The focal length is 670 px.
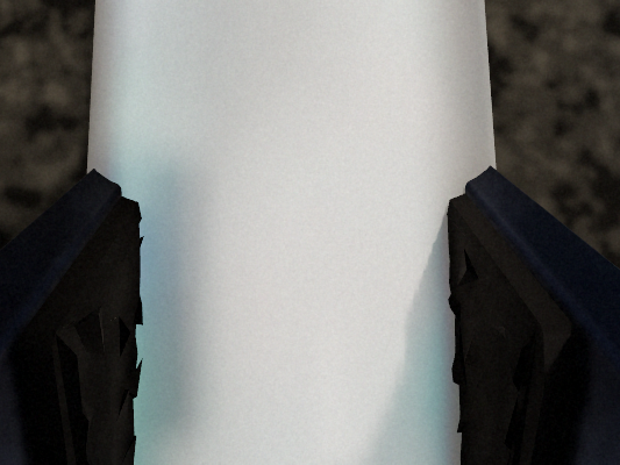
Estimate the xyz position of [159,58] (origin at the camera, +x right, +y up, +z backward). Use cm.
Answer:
(-1.4, 1.6, -6.2)

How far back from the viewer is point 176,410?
55 mm

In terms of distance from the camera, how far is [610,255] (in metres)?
0.128

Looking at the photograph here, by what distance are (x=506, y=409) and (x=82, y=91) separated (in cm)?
11.2

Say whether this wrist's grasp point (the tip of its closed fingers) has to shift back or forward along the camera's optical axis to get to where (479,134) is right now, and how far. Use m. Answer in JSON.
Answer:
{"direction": "back", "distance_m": 0.022}

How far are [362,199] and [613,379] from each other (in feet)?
0.089

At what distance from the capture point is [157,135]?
61mm

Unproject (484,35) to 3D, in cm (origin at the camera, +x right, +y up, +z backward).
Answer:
(1.9, 2.2, -7.4)

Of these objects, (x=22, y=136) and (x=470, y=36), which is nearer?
(x=470, y=36)

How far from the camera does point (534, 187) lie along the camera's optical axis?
5.11 inches

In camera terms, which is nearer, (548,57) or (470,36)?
(470,36)

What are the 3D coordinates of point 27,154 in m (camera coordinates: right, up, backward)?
(-0.055, 0.015, -0.129)

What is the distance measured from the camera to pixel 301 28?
0.059 metres

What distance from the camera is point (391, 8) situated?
6.2 cm

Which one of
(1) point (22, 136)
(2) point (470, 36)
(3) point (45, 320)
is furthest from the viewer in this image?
(1) point (22, 136)

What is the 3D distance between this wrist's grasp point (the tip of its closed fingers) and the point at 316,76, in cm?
3.4

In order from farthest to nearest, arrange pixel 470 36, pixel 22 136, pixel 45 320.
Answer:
pixel 22 136
pixel 470 36
pixel 45 320

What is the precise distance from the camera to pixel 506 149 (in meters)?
0.131

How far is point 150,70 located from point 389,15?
23mm

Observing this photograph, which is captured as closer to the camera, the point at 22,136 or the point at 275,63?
the point at 275,63

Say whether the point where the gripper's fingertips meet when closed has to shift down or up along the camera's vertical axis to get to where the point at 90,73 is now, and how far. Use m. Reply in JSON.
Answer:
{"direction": "up", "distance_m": 0.031}

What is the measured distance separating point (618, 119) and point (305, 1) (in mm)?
95

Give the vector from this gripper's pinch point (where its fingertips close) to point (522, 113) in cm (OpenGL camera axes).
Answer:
(4.5, 2.3, -4.2)

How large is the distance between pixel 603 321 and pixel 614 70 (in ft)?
0.368

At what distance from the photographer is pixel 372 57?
60 mm

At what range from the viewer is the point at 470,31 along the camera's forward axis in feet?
0.228

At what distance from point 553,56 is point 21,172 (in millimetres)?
108
